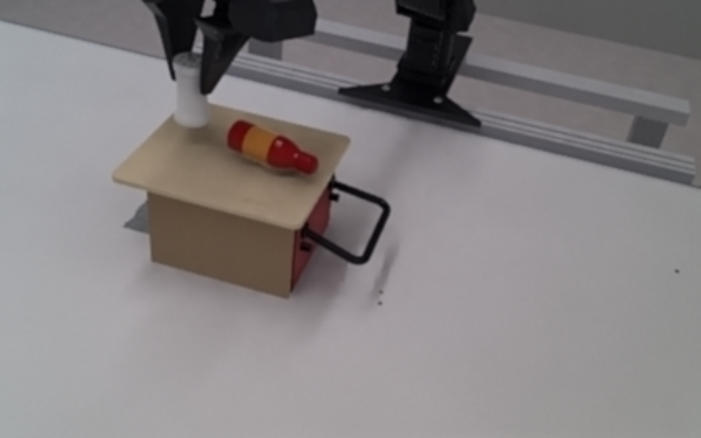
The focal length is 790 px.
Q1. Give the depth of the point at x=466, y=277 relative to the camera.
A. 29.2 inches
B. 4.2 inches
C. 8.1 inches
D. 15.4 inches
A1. A.

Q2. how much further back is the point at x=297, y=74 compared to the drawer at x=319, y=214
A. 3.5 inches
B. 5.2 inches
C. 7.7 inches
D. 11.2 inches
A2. D.

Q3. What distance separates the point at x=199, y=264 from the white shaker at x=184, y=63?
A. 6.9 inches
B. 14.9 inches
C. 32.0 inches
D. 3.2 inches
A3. A.

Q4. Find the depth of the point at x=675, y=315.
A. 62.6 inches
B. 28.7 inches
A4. B.

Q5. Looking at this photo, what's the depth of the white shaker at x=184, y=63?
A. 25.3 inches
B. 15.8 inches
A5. A.

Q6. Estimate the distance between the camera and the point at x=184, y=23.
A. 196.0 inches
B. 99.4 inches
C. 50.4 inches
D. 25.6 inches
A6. D.

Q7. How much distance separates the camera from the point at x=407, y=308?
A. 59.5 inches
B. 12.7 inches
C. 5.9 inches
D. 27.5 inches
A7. D.

